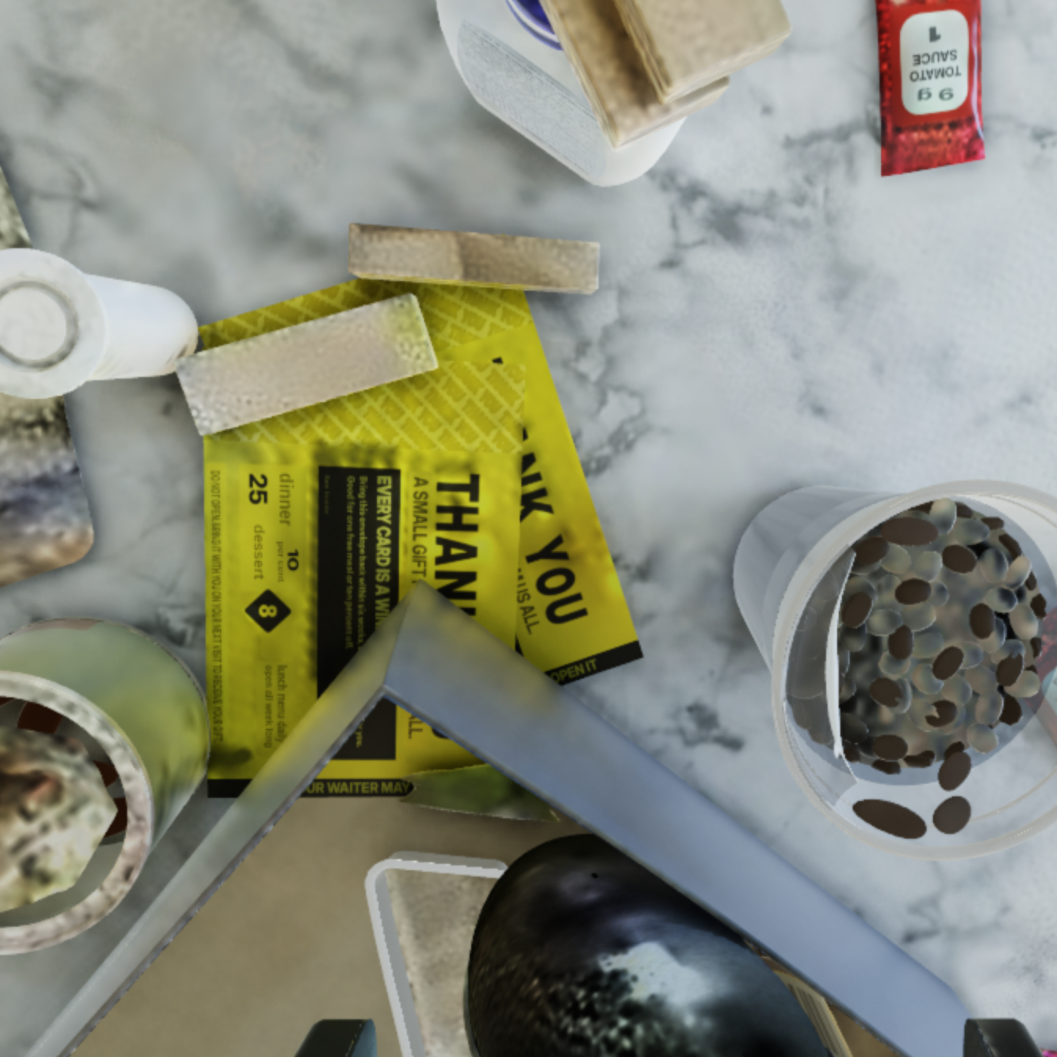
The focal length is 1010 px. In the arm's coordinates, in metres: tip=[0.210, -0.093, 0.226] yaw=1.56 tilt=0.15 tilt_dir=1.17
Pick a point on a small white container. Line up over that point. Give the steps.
Small white container: pixel (63, 327)
Going straight down, the gripper lands at: (575, 611)
Offset right in the picture: about -0.126 m
Offset up in the picture: about 0.096 m
Picture right, in the arm's axes = (cos(yaw), sin(yaw)) = (cos(1.56), sin(1.56)) = (0.011, 1.000)
Picture up, in the arm's axes = (-sin(yaw), cos(yaw)) = (-1.000, 0.011)
Move = offset right * picture right + offset up * picture up = -0.126 * (0.011, 1.000) + 0.096 * (-1.000, 0.011) = (-0.097, -0.125) m
Target = tip + move = (0.210, -0.093) + (-0.097, -0.125) = (0.113, -0.218) m
Distance to move = sqrt((-0.097)^2 + (-0.125)^2) = 0.158 m
Lined up already (within 0.02 m)? 0.158 >= 0.02, so no
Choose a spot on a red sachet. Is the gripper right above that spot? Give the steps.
Red sachet: pixel (936, 52)
Going straight down, the gripper lands at: (575, 611)
Offset right in the picture: about 0.123 m
Offset up in the picture: about 0.189 m
Picture right, in the arm's axes = (cos(yaw), sin(yaw)) = (cos(1.56), sin(1.56)) = (0.011, 1.000)
Picture up, in the arm's axes = (-sin(yaw), cos(yaw)) = (-1.000, 0.011)
Move = offset right * picture right + offset up * picture up = 0.123 * (0.011, 1.000) + 0.189 * (-1.000, 0.011) = (-0.188, 0.125) m
Target = tip + move = (0.210, -0.093) + (-0.188, 0.125) = (0.022, 0.032) m
Distance to move = sqrt((-0.188)^2 + 0.125^2) = 0.226 m
Lined up (within 0.02 m)? 0.226 >= 0.02, so no
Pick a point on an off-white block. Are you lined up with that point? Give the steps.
Off-white block: pixel (393, 344)
Going straight down, the gripper lands at: (575, 611)
Offset right in the picture: about -0.057 m
Offset up in the picture: about 0.092 m
Picture right, in the arm's axes = (cos(yaw), sin(yaw)) = (cos(1.56), sin(1.56)) = (0.011, 1.000)
Picture up, in the arm's axes = (-sin(yaw), cos(yaw)) = (-1.000, 0.011)
Move = offset right * picture right + offset up * picture up = -0.057 * (0.011, 1.000) + 0.092 * (-1.000, 0.011) = (-0.093, -0.056) m
Target = tip + move = (0.210, -0.093) + (-0.093, -0.056) = (0.117, -0.149) m
Distance to move = sqrt((-0.093)^2 + (-0.056)^2) = 0.109 m
Lined up (within 0.02 m)? 0.109 >= 0.02, so no
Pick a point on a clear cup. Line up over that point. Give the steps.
Clear cup: pixel (1035, 583)
Going straight down, the gripper lands at: (575, 611)
Offset right in the picture: about 0.126 m
Offset up in the picture: about 0.026 m
Picture right, in the arm's axes = (cos(yaw), sin(yaw)) = (cos(1.56), sin(1.56)) = (0.011, 1.000)
Picture up, in the arm's axes = (-sin(yaw), cos(yaw)) = (-1.000, 0.011)
Move = offset right * picture right + offset up * picture up = 0.126 * (0.011, 1.000) + 0.026 * (-1.000, 0.011) = (-0.025, 0.126) m
Target = tip + move = (0.210, -0.093) + (-0.025, 0.126) = (0.185, 0.033) m
Distance to move = sqrt((-0.025)^2 + 0.126^2) = 0.128 m
Lined up already (within 0.02 m)? 0.128 >= 0.02, so no
